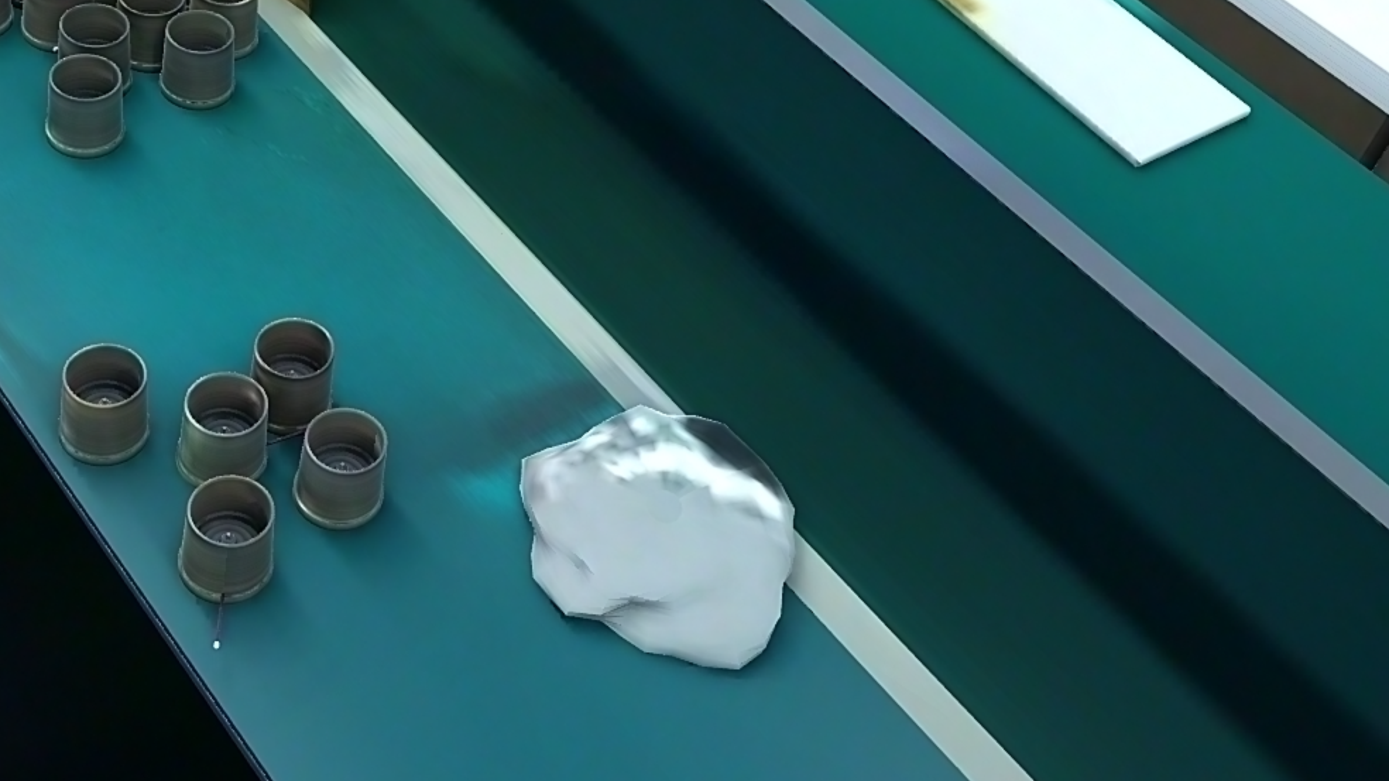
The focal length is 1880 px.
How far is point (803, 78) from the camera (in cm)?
176.9
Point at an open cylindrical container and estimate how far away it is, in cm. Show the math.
Pixel: (213, 410)
Opposite edges: (182, 477), (265, 391)
Size in the image = √((265 − 182)² + (477 − 391)²) = 120 px
Real size ≈ 8.5 cm
Distance = focal length × real size / size in the image = 1880 × 8.5 / 120 = 133.2 cm
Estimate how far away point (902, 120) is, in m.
1.75
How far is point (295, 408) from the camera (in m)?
1.34
